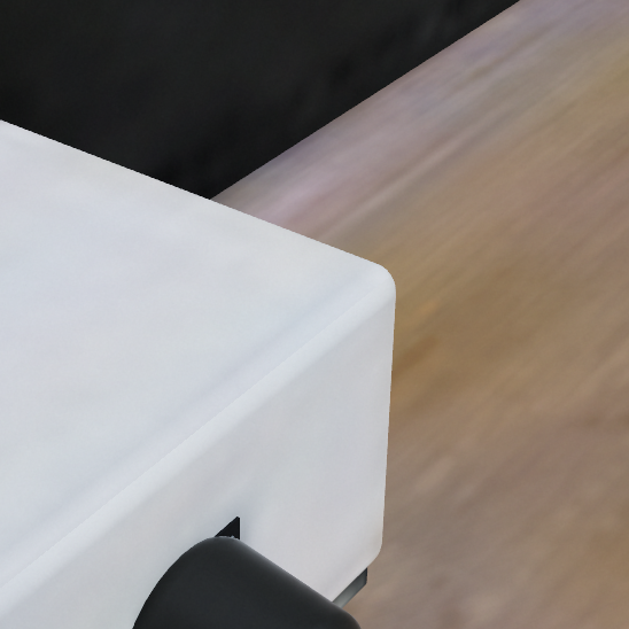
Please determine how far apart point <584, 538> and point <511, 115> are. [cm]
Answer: roughly 11.7 cm
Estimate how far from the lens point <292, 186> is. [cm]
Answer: roughly 31.6 cm
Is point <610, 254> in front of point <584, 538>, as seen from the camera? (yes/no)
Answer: no
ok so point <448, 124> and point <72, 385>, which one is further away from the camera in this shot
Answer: point <448, 124>
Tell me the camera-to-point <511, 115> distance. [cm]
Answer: roughly 34.1 cm
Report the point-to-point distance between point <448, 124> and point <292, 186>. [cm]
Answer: roughly 3.7 cm
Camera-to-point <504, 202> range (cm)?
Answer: roughly 31.5 cm
